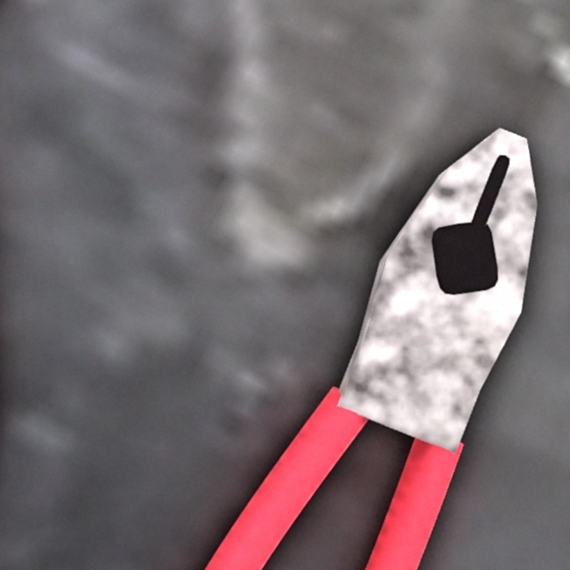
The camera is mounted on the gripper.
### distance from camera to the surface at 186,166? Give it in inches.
7.8 in.

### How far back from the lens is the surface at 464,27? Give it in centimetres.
19.9 cm.

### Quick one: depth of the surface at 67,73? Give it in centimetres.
19.7 cm.

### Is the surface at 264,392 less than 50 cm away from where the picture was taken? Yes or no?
Yes.

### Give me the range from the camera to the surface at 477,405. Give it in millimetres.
197 mm.

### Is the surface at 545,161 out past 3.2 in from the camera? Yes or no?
Yes.

